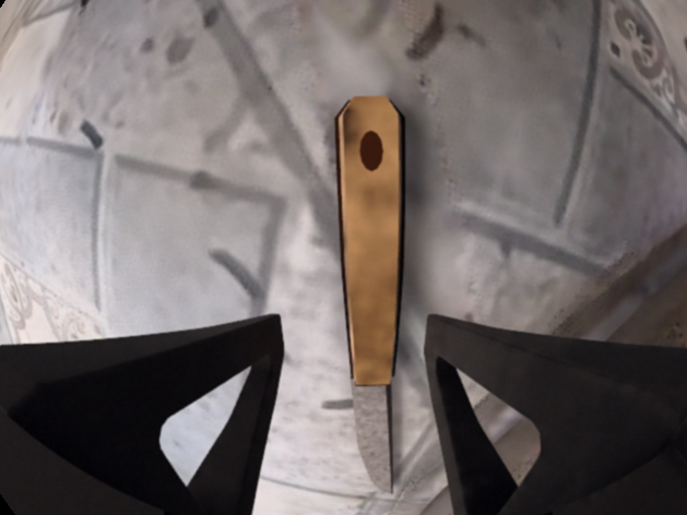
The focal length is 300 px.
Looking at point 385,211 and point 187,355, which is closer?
point 187,355

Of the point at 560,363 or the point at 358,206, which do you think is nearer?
the point at 560,363

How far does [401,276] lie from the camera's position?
0.098m

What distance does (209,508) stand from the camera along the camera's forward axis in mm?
45

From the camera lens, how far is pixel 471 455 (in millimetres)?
54

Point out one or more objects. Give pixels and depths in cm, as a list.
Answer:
- knife (375, 160): 8.2 cm

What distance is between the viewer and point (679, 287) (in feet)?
0.236

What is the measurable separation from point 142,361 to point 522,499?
0.178 ft

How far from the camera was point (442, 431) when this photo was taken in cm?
6.4

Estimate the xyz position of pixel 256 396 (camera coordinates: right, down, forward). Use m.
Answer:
(-0.023, 0.036, 0.069)

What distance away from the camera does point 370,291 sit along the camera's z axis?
0.094 metres

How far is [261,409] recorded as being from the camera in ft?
0.220

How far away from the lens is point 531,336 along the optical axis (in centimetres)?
4.2

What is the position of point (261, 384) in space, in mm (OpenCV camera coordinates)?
(-22, 34, 72)

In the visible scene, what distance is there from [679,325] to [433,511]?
0.495 ft

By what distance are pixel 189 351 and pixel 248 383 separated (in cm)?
3.8

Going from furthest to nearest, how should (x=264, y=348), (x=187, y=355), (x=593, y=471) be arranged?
(x=264, y=348) → (x=187, y=355) → (x=593, y=471)
